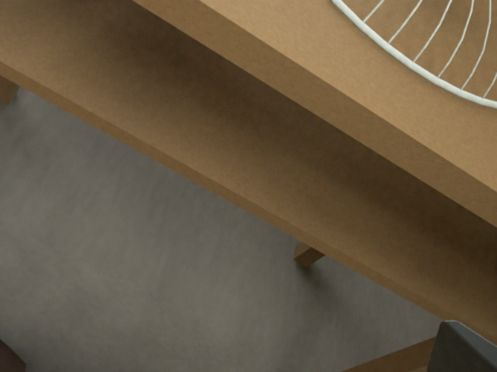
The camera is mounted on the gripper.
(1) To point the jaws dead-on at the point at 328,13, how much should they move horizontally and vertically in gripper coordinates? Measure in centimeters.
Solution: To line the gripper up with the point at 328,13 in its own frame, it should move 8.7 centimeters right and 2.7 centimeters down.
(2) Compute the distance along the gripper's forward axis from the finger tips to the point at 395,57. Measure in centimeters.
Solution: In the pointing direction, the distance still to close between the jaws and the point at 395,57 is 35.9 centimeters.
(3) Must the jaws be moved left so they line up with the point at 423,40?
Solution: No.
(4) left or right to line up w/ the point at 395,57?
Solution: Relative to the gripper, the point at 395,57 is on the right.
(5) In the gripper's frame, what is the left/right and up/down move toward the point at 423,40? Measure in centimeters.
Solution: In the gripper's own frame, pointing the fingers straight at the point at 423,40 calls for a shift of 17.4 centimeters right and 5.8 centimeters down.
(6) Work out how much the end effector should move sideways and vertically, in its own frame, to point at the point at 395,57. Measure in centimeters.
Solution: In the gripper frame, pointing the fingers straight at the point at 395,57 calls for a shift of 13.9 centimeters right and 5.8 centimeters down.
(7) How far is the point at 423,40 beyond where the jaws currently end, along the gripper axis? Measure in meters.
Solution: Along the tool axis, the point at 423,40 sits beyond the tool tip by 0.403 meters.
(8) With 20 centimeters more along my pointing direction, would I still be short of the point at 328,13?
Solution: Yes.
